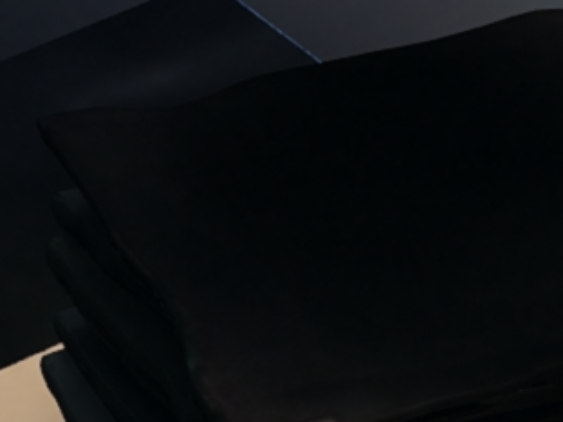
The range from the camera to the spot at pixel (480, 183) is 87.3 cm.
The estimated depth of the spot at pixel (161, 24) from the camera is 161.4 cm.
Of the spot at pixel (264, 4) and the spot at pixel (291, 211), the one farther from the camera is the spot at pixel (264, 4).
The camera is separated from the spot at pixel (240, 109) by 91.5 cm.
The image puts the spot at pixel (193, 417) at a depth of 84.3 cm.
